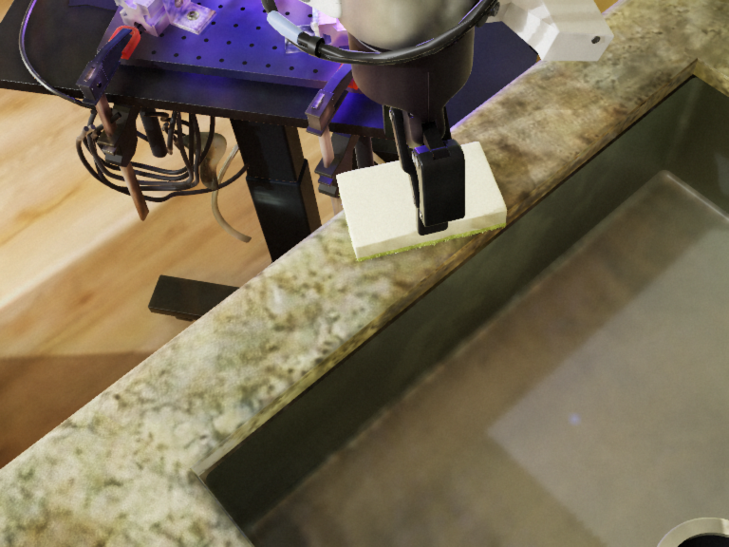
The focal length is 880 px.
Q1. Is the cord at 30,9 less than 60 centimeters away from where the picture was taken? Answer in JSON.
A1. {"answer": false}

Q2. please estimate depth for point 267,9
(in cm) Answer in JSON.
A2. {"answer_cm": 51.4}

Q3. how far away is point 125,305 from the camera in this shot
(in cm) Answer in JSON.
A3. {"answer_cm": 164.5}

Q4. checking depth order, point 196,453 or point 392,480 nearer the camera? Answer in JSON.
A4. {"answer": "point 196,453"}

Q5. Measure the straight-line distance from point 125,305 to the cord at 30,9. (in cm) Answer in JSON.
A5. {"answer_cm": 77.2}

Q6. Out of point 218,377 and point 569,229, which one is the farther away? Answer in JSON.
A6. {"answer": "point 569,229"}

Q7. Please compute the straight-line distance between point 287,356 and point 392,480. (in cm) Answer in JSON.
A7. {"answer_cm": 17.3}

